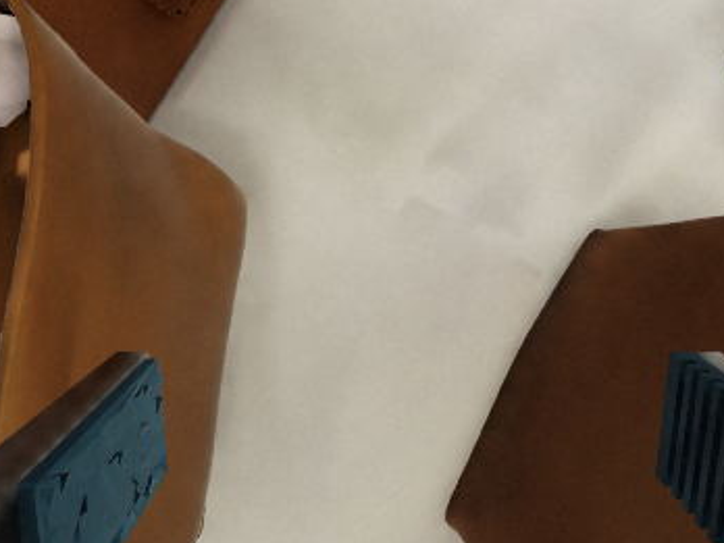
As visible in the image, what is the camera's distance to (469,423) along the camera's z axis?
1.583 ft

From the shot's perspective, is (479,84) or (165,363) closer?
(165,363)

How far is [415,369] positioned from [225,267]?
20.7 centimetres

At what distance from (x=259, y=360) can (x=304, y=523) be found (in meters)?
0.13

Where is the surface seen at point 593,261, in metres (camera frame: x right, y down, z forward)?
(0.168, -0.007, 0.443)

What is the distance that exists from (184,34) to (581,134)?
63.6 centimetres

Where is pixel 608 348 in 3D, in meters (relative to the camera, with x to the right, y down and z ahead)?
(0.155, 0.049, 0.384)

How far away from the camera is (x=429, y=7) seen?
0.44 meters

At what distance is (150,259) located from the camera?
217 mm

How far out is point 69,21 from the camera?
861 mm

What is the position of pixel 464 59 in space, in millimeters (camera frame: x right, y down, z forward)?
(76, -155, 453)

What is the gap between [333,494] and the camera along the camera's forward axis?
46.6 cm

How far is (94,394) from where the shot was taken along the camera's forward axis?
9.1 centimetres

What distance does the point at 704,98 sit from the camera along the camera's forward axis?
1.626ft

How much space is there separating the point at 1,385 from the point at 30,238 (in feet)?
0.12

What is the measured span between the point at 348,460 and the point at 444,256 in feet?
0.56

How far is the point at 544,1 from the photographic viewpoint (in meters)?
0.46

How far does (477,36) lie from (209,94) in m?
0.20

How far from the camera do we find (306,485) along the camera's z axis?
46.1 cm
